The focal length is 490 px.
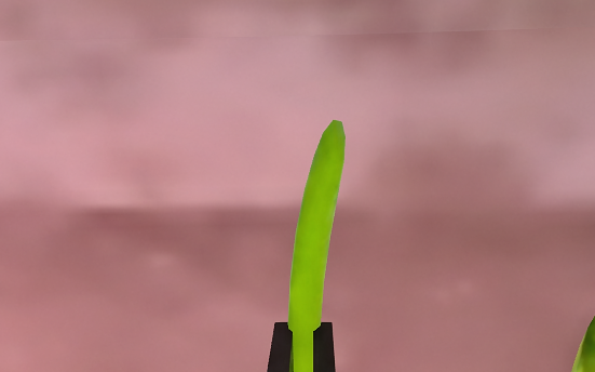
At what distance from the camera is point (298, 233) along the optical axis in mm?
161

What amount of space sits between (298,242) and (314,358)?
0.04 meters

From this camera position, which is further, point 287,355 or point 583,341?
point 583,341

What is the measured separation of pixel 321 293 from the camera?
0.548 ft

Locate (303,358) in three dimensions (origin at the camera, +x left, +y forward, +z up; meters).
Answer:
(-0.002, 0.170, -0.060)

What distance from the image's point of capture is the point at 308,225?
0.517ft

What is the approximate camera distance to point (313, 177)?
0.15m

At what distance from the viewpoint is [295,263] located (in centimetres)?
16.3

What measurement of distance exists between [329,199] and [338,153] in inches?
0.60

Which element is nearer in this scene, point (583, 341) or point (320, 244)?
point (320, 244)

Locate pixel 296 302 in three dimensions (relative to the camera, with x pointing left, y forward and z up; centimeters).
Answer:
(0.0, 16.5, -3.9)

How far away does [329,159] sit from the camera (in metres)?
0.15

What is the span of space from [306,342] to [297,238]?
1.46 inches

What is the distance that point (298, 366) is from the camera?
171 millimetres

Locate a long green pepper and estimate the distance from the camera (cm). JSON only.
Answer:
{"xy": [309, 262], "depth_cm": 16.1}

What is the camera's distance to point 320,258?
0.529 ft

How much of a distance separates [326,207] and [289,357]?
0.160 feet
